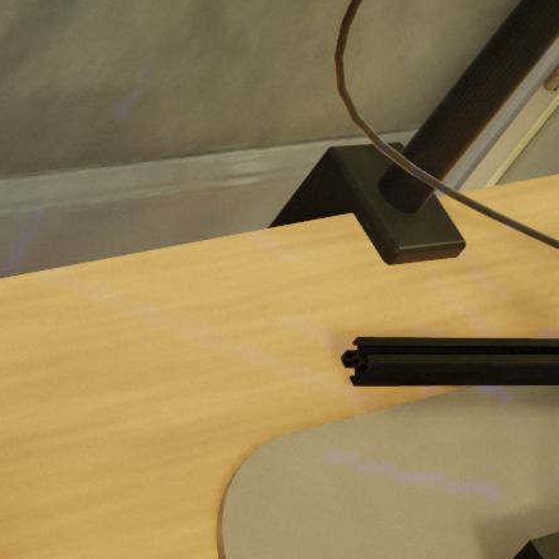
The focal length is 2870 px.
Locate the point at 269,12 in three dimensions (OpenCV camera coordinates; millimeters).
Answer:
(-8, -232, 2495)

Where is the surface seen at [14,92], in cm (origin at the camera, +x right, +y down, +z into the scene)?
(-21.9, -15.5, 237.4)

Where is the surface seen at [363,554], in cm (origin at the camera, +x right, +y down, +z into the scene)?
(4.2, 13.8, 143.2)

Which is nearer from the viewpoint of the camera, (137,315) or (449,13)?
(137,315)

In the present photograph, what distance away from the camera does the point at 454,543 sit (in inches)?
57.95

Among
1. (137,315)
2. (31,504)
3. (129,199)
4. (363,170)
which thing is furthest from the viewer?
(129,199)

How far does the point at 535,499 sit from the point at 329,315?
0.15 meters

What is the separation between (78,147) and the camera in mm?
2505

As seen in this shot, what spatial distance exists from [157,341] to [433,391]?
0.561ft

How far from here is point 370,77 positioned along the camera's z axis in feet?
8.85

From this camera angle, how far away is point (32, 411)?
139.0 centimetres

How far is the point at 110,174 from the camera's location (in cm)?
256.7

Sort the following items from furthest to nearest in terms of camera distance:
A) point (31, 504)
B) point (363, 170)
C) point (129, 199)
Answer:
point (129, 199) → point (363, 170) → point (31, 504)

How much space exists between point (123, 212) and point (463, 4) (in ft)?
1.23

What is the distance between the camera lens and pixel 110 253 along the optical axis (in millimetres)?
2673

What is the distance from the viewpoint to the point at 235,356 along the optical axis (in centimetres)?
149.0

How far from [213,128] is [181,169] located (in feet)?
0.17

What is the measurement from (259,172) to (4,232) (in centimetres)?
29.1

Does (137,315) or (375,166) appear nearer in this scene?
(137,315)

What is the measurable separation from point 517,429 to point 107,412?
0.26 m

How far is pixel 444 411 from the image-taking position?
5.041 feet

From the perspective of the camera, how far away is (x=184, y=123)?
8.444 feet

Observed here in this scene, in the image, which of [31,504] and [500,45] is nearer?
[31,504]
